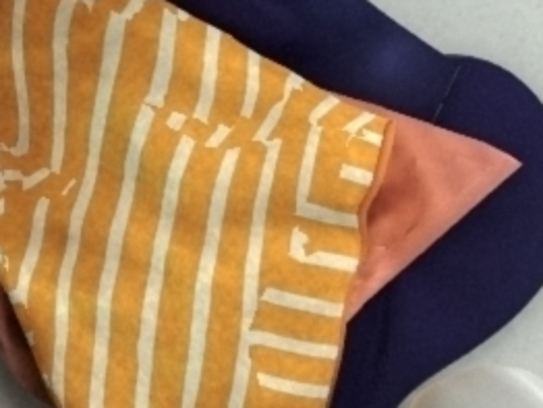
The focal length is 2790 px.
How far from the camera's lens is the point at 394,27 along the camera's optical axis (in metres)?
1.372

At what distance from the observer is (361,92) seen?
136.2cm

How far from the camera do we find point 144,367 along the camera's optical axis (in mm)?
1298

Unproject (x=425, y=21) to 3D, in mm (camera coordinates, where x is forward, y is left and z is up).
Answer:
(1412, -78, 92)

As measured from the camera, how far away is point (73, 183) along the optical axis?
131.7 centimetres

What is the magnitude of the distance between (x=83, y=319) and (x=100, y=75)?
11.6 centimetres

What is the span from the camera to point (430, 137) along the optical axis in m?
1.337

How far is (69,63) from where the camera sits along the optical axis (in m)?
1.319

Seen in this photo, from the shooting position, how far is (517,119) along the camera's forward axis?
1382mm

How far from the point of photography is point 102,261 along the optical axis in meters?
1.300

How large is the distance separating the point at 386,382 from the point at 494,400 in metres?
0.187

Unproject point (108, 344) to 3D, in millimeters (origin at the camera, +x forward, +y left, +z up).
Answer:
(1299, 76, -66)

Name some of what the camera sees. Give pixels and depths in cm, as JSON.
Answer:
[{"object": "orange cloth", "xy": [239, 193], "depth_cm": 128.5}]
